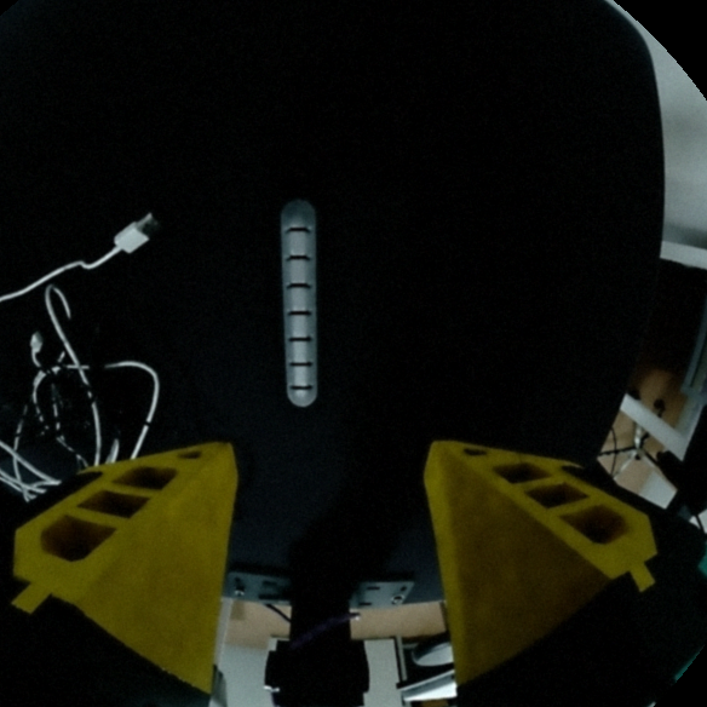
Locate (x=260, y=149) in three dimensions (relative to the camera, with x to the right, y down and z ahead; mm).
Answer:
(-49, -116, 156)

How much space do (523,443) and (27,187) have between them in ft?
1.46

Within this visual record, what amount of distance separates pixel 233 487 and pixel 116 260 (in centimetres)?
17.7

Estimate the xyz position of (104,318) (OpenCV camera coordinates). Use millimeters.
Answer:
(-168, -26, 177)

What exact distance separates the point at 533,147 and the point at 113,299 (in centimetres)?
29.6

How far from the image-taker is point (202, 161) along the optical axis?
153 mm

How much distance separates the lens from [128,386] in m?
0.20

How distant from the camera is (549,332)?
0.21 m

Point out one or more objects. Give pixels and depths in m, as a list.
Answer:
- black cable (26, 436): 0.157 m
- white cable (144, 228): 0.153 m

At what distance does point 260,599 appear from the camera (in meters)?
0.26

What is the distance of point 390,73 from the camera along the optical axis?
145 mm

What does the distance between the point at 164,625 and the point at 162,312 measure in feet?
0.62

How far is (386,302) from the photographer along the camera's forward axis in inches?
7.64

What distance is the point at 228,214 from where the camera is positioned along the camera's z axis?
16.7 cm

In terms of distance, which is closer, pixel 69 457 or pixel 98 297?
pixel 98 297

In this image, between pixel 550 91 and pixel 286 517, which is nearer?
pixel 550 91

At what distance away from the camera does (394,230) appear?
0.590ft
